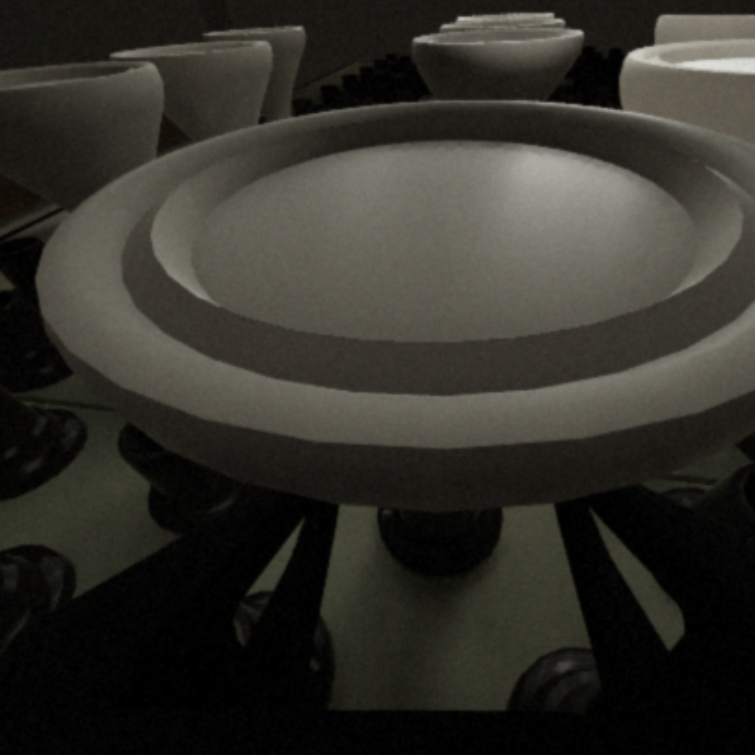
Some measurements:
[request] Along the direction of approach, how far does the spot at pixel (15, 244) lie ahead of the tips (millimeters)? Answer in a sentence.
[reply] Moving straight along its axis, the tool tip reaches the level of the spot at pixel (15, 244) after 224 millimeters.
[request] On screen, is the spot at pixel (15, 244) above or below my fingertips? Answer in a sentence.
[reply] In the picture, the spot at pixel (15, 244) is above the fingertips.
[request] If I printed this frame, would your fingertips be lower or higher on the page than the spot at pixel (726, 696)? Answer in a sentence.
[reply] In the frame, the fingertips appear higher than the spot at pixel (726, 696).
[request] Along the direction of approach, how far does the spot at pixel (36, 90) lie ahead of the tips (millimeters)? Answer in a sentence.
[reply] Moving straight along its axis, the tool tip reaches the level of the spot at pixel (36, 90) after 123 millimeters.
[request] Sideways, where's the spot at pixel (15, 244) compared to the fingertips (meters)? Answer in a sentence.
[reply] The arm's lateral step to align the jaws with the spot at pixel (15, 244) is 0.347 meters left.
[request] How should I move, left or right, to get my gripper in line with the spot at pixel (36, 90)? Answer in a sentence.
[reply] Measured against the claw, the spot at pixel (36, 90) lies left.
